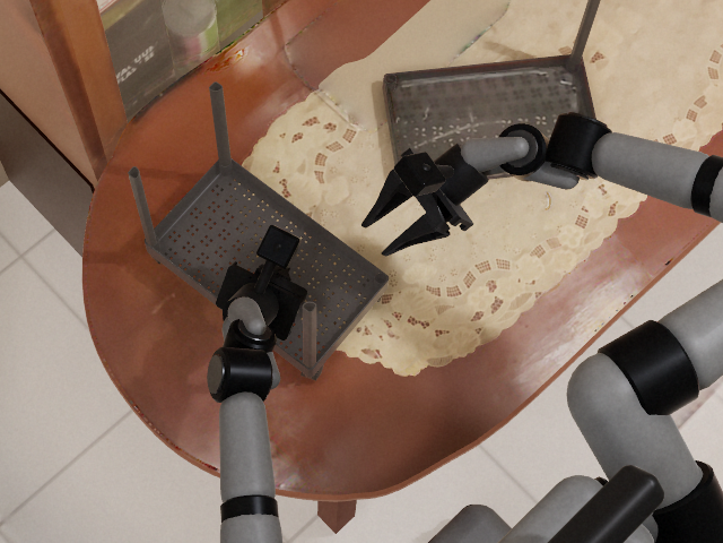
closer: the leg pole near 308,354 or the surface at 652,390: surface at 652,390
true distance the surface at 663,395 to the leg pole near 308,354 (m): 0.56
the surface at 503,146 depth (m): 1.63
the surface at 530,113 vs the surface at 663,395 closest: surface at 663,395
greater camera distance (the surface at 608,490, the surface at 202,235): surface at 202,235
